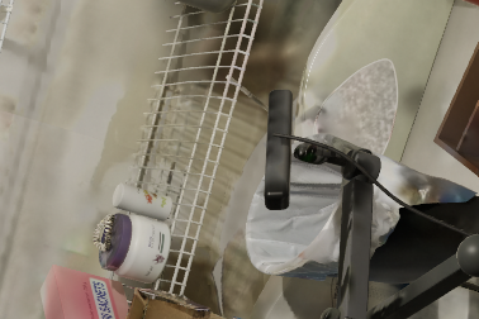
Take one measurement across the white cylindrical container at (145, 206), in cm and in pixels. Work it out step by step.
Physical size ~ 9.8 cm
Edge pixels: (114, 194), (170, 210)
Size in pixels = sqrt((170 - 114)**2 + (210 - 194)**2) = 58 px
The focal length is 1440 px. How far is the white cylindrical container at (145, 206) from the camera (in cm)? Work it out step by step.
Depth = focal length * physical size / size in pixels = 1440 * 9.8 / 58 = 243.3 cm
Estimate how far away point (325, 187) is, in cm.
218.5
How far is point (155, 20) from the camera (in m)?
2.61
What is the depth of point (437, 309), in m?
2.15
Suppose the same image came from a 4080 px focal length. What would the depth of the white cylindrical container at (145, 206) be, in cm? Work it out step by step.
Depth = focal length * physical size / size in pixels = 4080 * 9.8 / 58 = 689.4 cm
